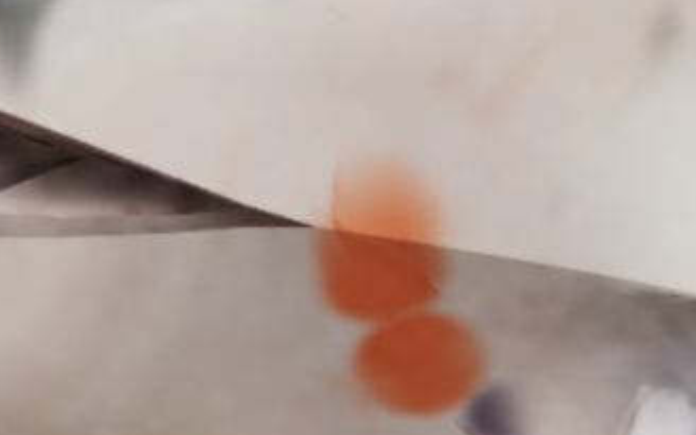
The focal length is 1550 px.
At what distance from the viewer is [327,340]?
172 millimetres

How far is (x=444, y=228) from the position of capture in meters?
0.17

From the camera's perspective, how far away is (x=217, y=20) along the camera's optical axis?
168 millimetres

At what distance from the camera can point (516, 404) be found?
177mm

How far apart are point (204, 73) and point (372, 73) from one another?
0.059 ft

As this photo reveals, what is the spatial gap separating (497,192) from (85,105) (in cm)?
4.5

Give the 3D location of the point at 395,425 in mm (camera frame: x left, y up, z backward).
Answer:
(-6, -24, -179)

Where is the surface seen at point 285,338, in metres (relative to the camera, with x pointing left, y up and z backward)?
(0.007, -0.013, -0.171)

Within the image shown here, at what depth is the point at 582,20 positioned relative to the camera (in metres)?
0.16

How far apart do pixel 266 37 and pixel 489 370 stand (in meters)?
0.04

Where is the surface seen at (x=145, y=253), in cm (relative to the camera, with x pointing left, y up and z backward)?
(2.2, -0.4, -16.7)

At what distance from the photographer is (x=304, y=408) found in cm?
17.6

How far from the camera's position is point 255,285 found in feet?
0.55

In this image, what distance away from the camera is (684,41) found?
6.49 inches

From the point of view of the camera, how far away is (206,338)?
6.68 inches
